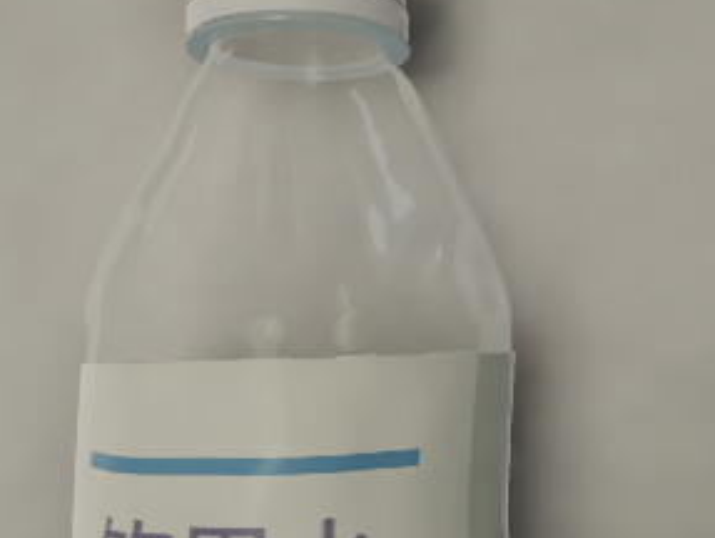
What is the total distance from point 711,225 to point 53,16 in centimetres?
12.4

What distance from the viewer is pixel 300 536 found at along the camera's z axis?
0.103 m

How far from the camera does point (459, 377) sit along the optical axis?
112 millimetres

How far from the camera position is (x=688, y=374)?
0.165 m

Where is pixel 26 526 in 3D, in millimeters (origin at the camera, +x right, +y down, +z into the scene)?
(-61, 48, 171)

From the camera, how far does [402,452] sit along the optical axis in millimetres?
107

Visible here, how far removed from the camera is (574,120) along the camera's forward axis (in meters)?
0.167

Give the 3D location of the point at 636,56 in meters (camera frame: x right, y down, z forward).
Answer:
(0.050, -0.038, 0.167)

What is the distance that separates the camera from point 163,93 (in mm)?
171

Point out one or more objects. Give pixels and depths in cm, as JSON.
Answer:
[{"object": "clear plastic bottle", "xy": [307, 454], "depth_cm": 10.3}]

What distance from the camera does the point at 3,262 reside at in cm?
17.2

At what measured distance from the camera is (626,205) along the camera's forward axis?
167mm
